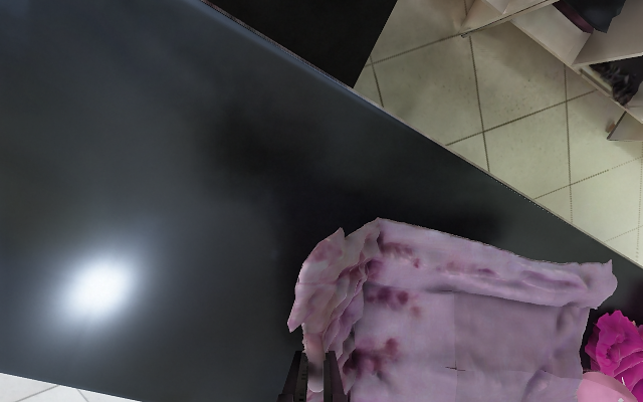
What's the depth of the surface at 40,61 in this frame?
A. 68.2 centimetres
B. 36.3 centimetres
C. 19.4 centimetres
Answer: C. 19.4 centimetres
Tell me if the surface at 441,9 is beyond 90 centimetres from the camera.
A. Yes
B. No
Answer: A. Yes
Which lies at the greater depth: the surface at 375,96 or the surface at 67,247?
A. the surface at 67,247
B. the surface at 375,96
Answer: B. the surface at 375,96
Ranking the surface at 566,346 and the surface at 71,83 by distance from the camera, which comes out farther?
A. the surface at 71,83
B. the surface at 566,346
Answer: B. the surface at 566,346
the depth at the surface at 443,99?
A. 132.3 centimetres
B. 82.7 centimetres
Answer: A. 132.3 centimetres
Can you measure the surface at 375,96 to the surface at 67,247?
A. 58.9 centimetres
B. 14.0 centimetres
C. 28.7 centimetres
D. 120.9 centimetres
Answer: D. 120.9 centimetres
